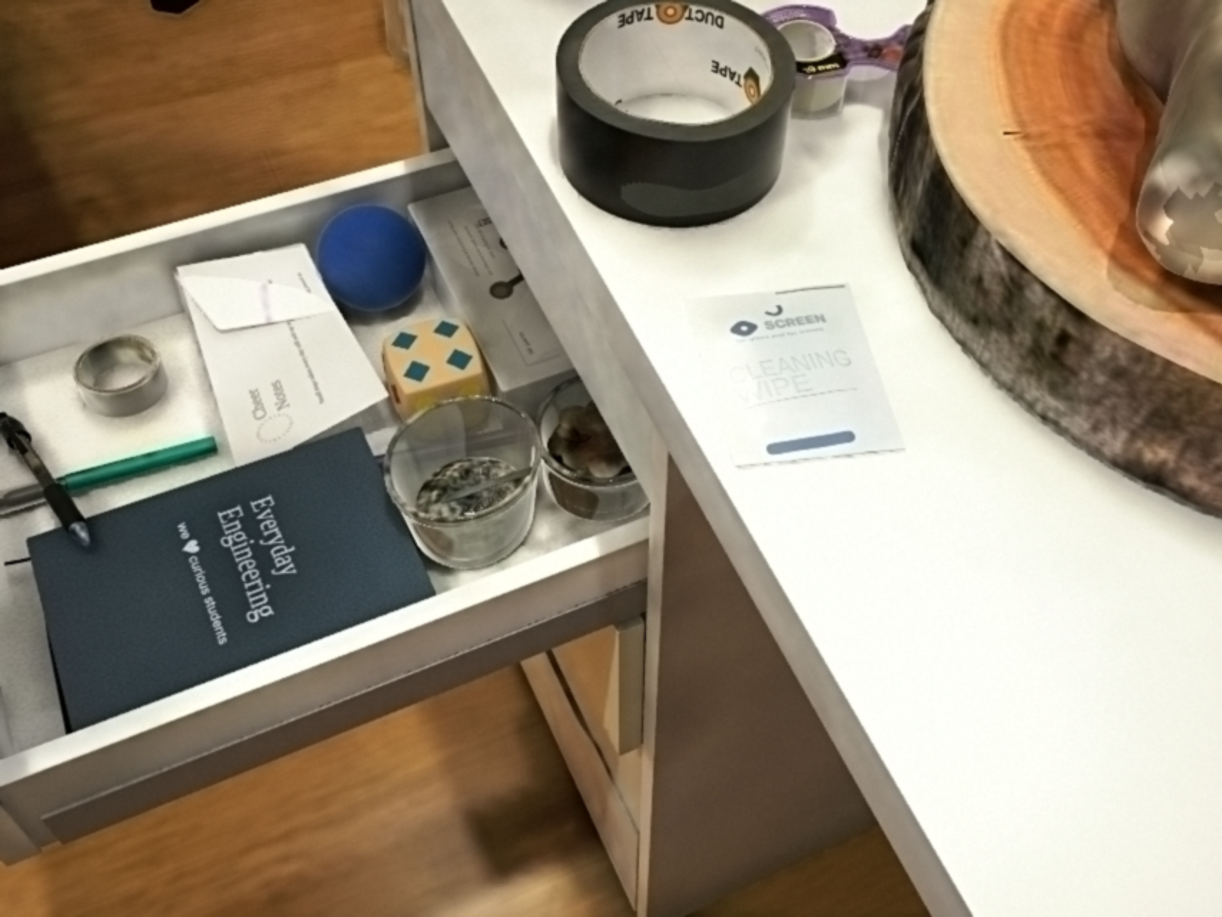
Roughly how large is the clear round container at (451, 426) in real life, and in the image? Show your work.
Actual size ≈ 9.4 cm
Edge pixels: (462, 395), (462, 568)
Apparent size = 568 - 395 = 173 px
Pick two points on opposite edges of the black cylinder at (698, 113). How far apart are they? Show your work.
Actual size ≈ 9.3 cm
Edge pixels: (557, 113), (790, 113)
Apparent size = 790 - 557 = 233 px
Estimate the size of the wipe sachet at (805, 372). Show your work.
Actual size ≈ 6.6 cm
Edge pixels: (707, 382), (876, 365)
Apparent size = √((876 - 707)² + (382 - 365)²) = 170 px
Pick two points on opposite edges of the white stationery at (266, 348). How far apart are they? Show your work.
Actual size ≈ 8.2 cm
Edge pixels: (206, 367), (346, 325)
Apparent size = √((346 - 206)² + (367 - 325)²) = 146 px
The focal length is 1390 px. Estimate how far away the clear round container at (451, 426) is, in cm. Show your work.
Distance = focal length × actual size / apparent size = 1390 × 9.4 / 173 = 75.5 cm
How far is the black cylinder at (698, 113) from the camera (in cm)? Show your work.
Distance = focal length × actual size / apparent size = 1390 × 9.3 / 233 = 55.5 cm
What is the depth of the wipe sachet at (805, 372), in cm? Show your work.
Distance = focal length × actual size / apparent size = 1390 × 6.6 / 170 = 54.0 cm
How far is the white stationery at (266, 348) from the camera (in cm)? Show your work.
Distance = focal length × actual size / apparent size = 1390 × 8.2 / 146 = 78.1 cm
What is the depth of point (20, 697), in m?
0.699
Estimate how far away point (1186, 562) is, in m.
0.492
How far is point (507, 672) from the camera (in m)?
1.279
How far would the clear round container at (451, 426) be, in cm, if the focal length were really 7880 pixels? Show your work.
Distance = focal length × actual size / apparent size = 7880 × 9.4 / 173 = 428.2 cm
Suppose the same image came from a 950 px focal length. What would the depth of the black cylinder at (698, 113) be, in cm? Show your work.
Distance = focal length × actual size / apparent size = 950 × 9.3 / 233 = 37.9 cm
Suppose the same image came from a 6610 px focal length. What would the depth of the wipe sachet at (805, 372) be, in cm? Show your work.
Distance = focal length × actual size / apparent size = 6610 × 6.6 / 170 = 256.6 cm
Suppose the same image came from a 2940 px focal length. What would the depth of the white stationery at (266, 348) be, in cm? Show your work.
Distance = focal length × actual size / apparent size = 2940 × 8.2 / 146 = 165.1 cm
